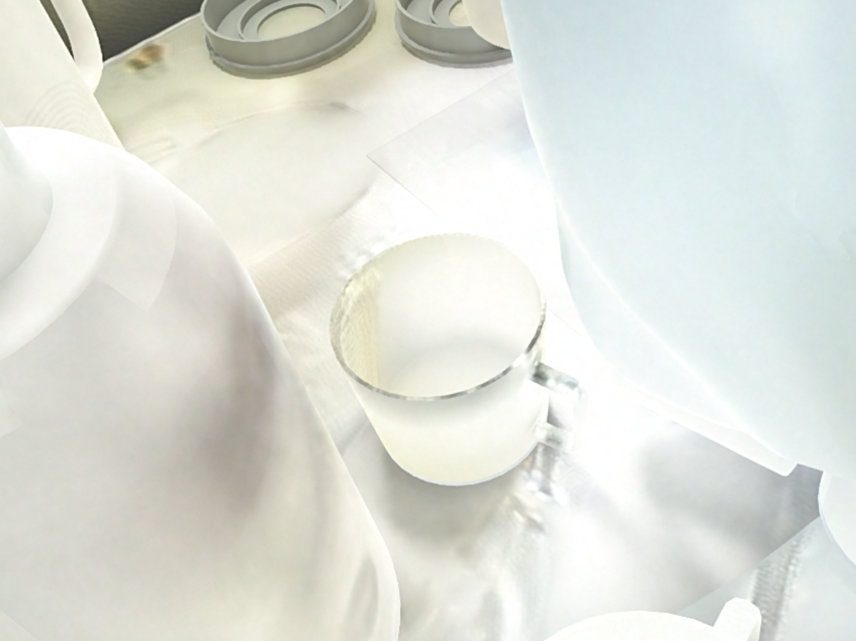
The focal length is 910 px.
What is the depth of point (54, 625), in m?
0.223
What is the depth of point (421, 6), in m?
0.670
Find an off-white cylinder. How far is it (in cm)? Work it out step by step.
Position in the image: (464, 297)
Endpoints: (406, 240), (502, 473)
Size in pixels = sqrt((502 - 406)^2 + (473 - 240)^2) = 252 px
Physical size: about 11.1 cm
Distance = focal length * physical size / size in pixels = 910 * 11.1 / 252 = 40.1 cm
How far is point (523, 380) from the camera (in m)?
0.360
